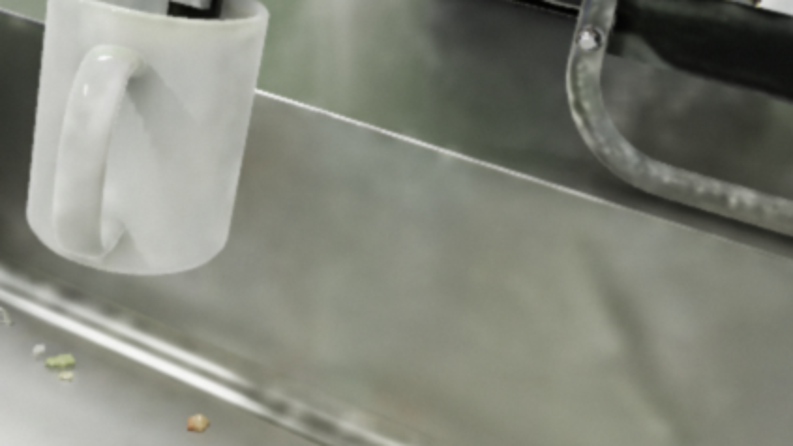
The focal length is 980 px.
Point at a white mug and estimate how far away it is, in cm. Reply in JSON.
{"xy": [149, 111], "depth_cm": 35.0}
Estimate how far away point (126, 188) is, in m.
0.36
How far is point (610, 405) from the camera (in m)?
0.46
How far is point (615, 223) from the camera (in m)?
0.44
